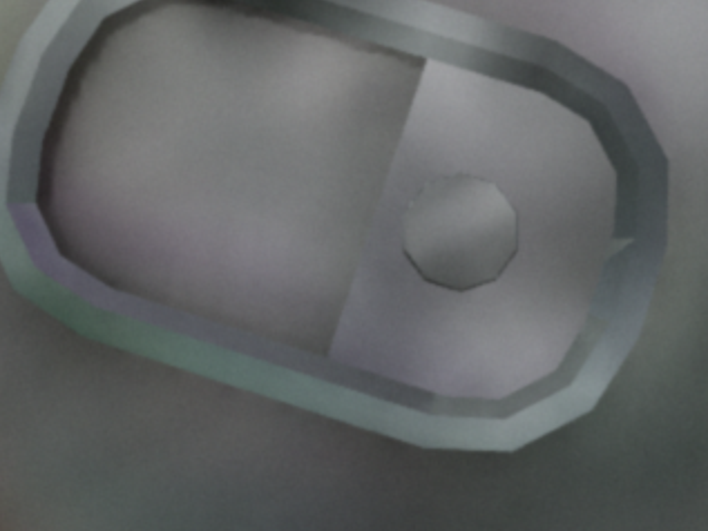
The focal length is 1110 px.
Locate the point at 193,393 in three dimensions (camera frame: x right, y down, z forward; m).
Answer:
(-0.005, 0.004, 0.038)

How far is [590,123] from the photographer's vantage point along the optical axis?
0.04 metres

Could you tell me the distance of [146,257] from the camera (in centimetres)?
3.9

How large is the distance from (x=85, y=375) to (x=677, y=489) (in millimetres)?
20

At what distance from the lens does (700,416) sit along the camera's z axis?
37 millimetres

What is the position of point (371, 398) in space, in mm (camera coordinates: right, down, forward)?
(1, 4, 36)

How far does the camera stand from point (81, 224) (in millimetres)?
39

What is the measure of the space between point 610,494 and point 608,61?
1.5 cm

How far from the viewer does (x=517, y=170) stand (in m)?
0.04

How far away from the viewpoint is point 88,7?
38 millimetres

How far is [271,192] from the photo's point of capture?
0.04 m

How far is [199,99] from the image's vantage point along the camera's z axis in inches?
1.53

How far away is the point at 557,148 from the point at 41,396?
1.9 centimetres

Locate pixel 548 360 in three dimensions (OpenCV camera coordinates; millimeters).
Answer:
(6, 3, 36)

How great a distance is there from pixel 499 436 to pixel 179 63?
1.7 cm

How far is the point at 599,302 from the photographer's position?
3.6 cm
